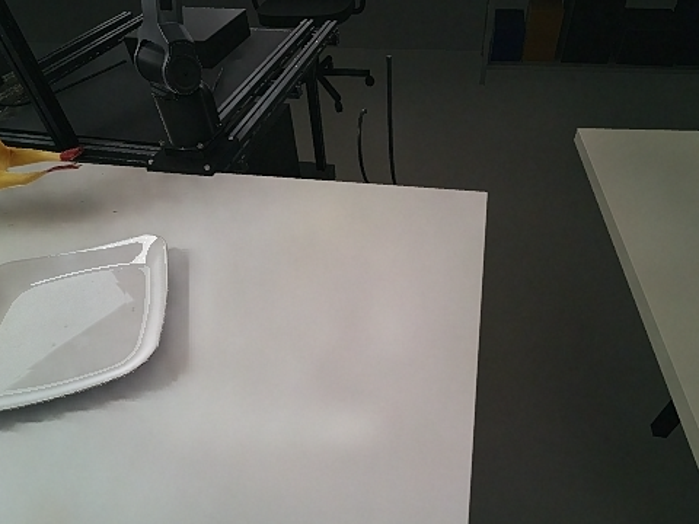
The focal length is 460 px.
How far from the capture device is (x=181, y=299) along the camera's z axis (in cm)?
57.4

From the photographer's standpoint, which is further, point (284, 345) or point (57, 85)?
point (57, 85)

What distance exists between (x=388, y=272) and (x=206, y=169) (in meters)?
0.382

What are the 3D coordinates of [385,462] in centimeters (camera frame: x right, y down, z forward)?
(3.3, 18.0, 40.8)

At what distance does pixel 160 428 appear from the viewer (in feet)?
1.482

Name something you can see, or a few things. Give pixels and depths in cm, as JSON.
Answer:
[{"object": "white plate", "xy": [41, 341], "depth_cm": 53.7}]

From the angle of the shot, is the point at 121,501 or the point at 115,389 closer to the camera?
the point at 121,501

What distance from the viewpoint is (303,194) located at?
71.4cm

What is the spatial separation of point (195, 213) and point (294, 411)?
37.7cm

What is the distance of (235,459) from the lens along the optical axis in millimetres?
423

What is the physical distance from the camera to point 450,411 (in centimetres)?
43.7

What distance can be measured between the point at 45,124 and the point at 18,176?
0.328 meters

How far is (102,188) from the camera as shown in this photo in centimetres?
77.0

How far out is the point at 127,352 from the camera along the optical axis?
1.685ft

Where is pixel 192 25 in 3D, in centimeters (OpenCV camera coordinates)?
(-41.3, -62.7, 123.1)

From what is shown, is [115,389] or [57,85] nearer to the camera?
[115,389]

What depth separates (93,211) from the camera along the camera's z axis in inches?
28.49

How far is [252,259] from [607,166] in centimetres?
56.8
